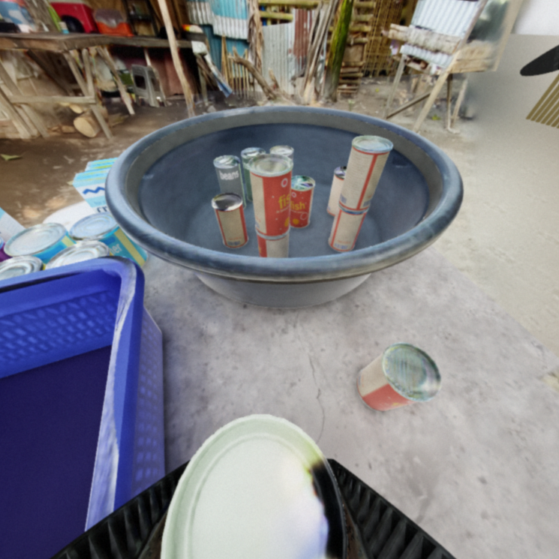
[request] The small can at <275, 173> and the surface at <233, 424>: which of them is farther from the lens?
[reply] The small can at <275, 173>.
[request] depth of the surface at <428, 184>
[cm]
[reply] ~31.6 centimeters.
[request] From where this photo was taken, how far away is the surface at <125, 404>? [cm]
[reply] ~14.9 centimeters.
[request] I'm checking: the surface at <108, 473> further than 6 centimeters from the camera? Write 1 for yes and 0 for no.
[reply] 1
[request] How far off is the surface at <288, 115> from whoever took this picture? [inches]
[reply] ~18.9 inches.
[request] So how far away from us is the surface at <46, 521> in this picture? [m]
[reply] ~0.194 meters.
